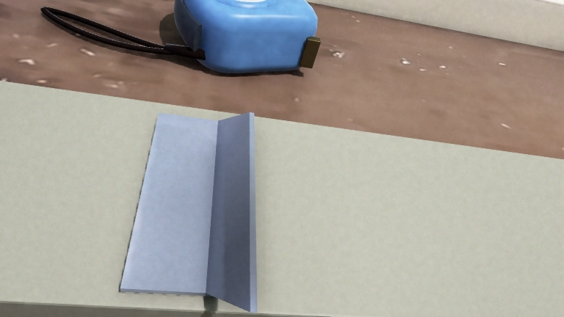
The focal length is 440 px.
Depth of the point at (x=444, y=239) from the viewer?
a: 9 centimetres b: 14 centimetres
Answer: b
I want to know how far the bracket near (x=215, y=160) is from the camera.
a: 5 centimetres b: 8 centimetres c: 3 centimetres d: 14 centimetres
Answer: d
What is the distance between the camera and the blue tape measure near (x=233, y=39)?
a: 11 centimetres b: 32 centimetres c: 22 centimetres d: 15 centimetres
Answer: c
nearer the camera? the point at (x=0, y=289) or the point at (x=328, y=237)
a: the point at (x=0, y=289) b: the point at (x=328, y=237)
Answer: a
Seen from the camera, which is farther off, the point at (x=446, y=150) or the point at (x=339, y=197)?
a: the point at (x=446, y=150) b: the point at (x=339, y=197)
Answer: a
